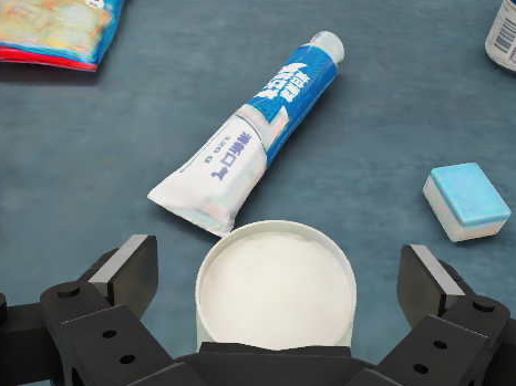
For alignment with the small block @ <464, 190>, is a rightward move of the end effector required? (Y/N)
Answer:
Y
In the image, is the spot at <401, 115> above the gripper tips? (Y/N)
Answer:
Y.
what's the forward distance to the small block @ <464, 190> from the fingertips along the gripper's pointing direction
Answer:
97 mm.
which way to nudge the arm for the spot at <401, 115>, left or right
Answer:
right
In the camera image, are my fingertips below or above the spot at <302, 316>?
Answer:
In the camera image, the fingertips are above the spot at <302, 316>.
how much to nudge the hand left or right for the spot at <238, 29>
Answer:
It comes to 43 mm left.
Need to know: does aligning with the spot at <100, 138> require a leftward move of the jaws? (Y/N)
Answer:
Y
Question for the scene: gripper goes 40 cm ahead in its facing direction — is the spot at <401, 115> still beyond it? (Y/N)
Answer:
N
